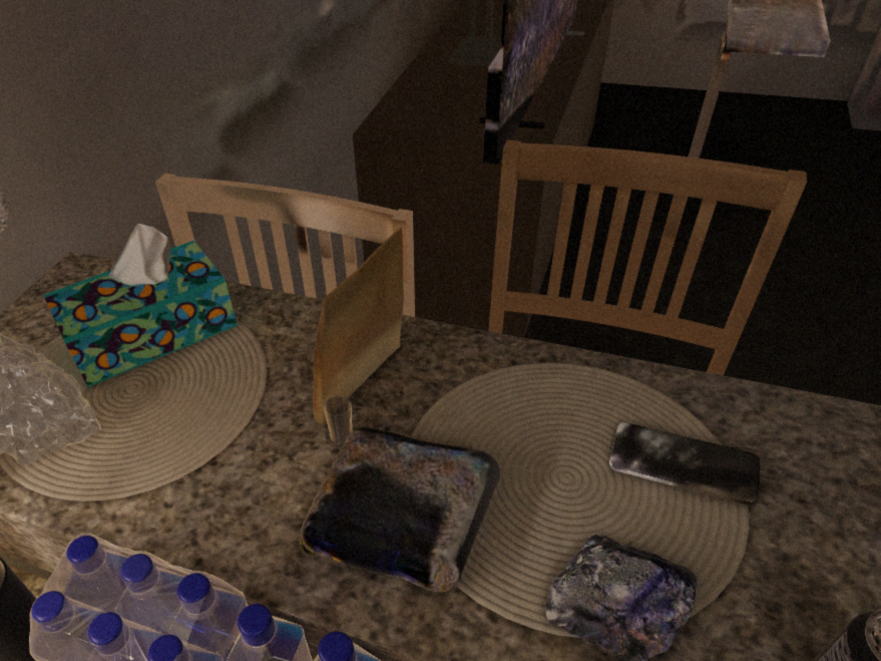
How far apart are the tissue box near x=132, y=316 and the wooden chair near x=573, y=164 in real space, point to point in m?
0.734
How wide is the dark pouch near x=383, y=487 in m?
0.168
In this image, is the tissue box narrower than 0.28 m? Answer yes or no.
Yes.
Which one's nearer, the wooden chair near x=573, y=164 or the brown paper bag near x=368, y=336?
brown paper bag
